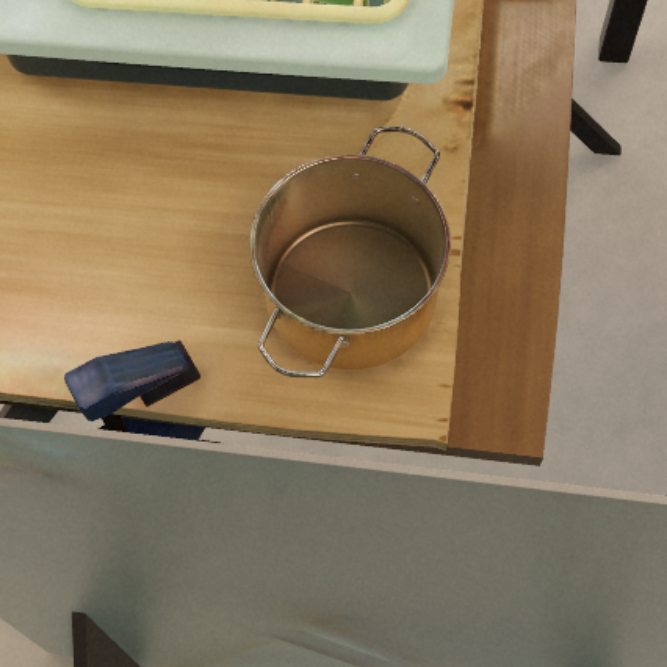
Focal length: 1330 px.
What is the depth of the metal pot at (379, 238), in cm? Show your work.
True size ≈ 10.9 cm
Edges: (342, 155), (361, 369)
Apparent size = √((361 - 342)² + (369 - 155)²) = 215 px
Distance = focal length × true size / apparent size = 1330 × 10.9 / 215 = 67.4 cm
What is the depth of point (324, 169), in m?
0.678
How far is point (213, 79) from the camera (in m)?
0.755
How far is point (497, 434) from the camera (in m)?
0.682
